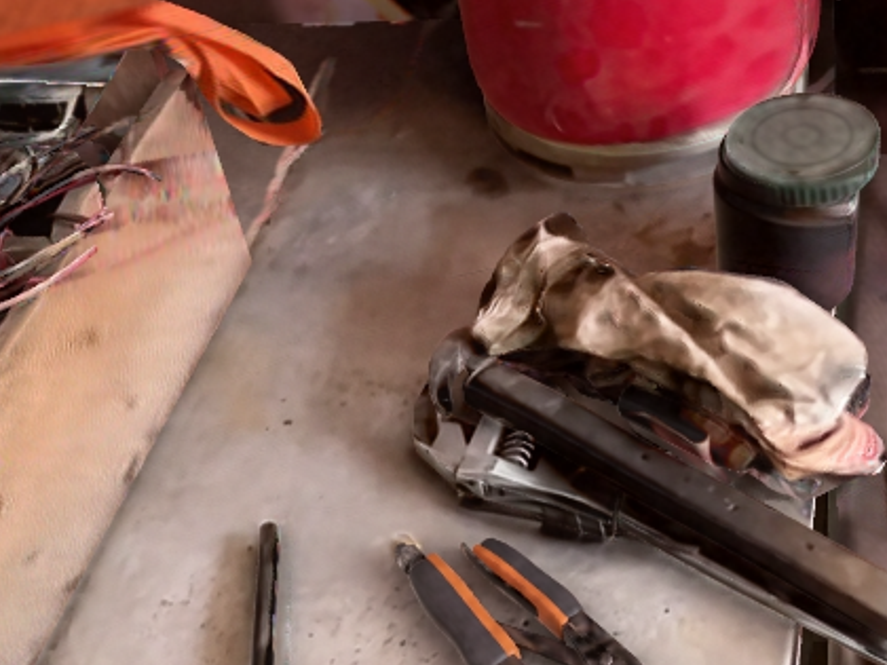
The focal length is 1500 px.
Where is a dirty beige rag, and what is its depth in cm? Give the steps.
Pixel: (740, 336)
Endpoints: (500, 258), (874, 430)
Apparent size = √((874 − 500)² + (430 − 258)²) = 412 px
Actual size ≈ 25.0 cm
Distance = focal length × actual size / apparent size = 1500 × 25.0 / 412 = 91.0 cm
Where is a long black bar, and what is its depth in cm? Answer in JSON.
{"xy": [647, 465], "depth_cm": 84.1}
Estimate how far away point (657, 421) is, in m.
0.867
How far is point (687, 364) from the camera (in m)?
0.847
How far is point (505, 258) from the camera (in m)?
0.941
